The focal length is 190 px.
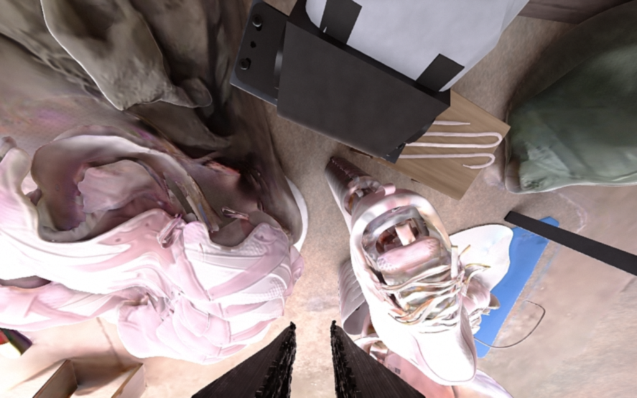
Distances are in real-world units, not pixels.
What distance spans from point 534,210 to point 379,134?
0.995m

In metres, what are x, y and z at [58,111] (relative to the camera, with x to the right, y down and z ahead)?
(-0.299, -0.101, 0.223)

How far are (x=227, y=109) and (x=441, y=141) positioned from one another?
42.3 cm

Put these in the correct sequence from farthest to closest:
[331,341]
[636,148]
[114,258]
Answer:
1. [636,148]
2. [114,258]
3. [331,341]

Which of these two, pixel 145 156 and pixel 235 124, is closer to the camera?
pixel 145 156

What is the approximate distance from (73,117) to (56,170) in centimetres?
13.0

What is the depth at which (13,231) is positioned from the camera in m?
0.137

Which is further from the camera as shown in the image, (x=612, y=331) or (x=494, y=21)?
(x=612, y=331)

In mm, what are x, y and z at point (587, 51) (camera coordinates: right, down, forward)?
(537, -294, 388)

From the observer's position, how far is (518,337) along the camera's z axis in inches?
38.06

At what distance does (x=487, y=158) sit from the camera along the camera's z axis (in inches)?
16.91

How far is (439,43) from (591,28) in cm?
73.4

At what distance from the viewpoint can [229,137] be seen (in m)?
0.308

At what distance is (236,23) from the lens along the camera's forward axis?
0.434m

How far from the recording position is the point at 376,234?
0.218 meters

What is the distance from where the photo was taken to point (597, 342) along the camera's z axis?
105.7cm

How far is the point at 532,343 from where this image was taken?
99.6 centimetres

